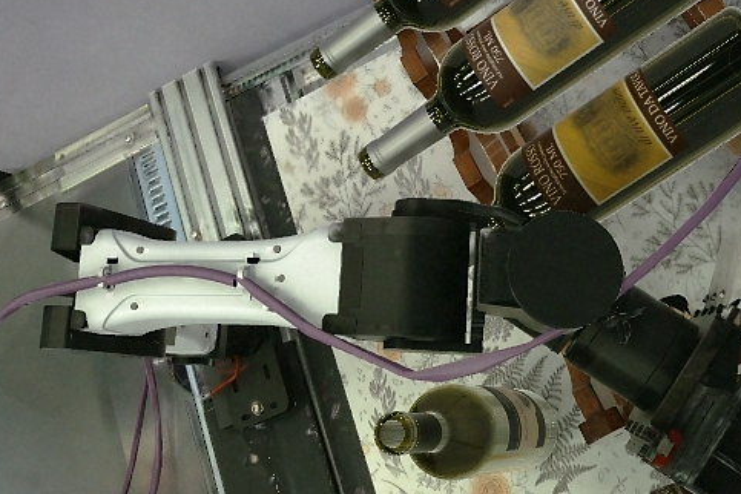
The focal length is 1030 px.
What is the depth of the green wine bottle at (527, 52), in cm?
73.7
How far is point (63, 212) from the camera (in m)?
0.642
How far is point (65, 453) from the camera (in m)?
1.161
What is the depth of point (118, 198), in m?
1.200
